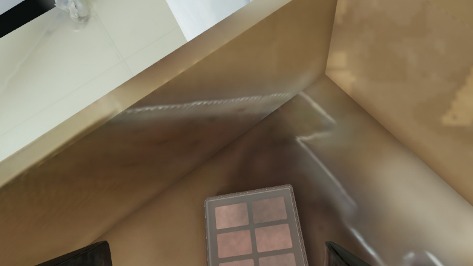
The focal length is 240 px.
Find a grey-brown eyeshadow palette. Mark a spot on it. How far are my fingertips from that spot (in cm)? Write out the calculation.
Where the fingertips would meet: at (214, 258), depth ≈ 8.5 cm
Grey-brown eyeshadow palette: at (261, 242), depth ≈ 13.6 cm
Forward = object depth - fingertip depth = 13.6 - 8.5 = 5.1 cm
Right of the fingertips ≈ 1.9 cm
Down from the fingertips ≈ 1.7 cm
Distance = √(forward² + right² + down²) = √(5.1² + 1.9² + 1.7²) = 5.7 cm
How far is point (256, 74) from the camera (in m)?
0.136
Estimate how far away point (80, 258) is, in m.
0.071
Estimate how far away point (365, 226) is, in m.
0.144
